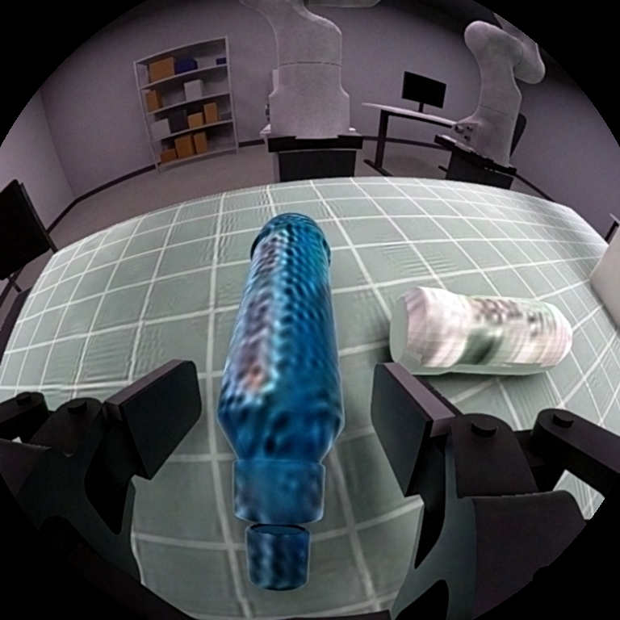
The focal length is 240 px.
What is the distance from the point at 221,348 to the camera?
4.51 inches

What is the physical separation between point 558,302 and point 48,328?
1.470 ft

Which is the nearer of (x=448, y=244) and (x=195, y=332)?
(x=195, y=332)

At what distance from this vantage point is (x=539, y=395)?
0.090 meters

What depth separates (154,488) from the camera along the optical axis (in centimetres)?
6.9

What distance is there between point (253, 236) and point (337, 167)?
304 millimetres

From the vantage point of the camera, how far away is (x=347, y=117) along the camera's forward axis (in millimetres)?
344

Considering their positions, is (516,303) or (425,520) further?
(516,303)

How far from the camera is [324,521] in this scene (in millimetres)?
66

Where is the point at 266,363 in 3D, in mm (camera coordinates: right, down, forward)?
(-12, 15, 64)

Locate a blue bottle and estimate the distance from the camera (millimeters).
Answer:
(271, 381), 60 millimeters

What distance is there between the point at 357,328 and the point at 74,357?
0.605ft

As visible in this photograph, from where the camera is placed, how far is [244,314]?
0.081 meters

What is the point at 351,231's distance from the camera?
179mm

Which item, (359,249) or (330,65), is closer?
(359,249)

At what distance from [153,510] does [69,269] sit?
0.253 m

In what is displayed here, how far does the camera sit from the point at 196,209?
211 millimetres

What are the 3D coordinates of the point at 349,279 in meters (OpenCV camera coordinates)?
(0.024, -0.018, 0.145)
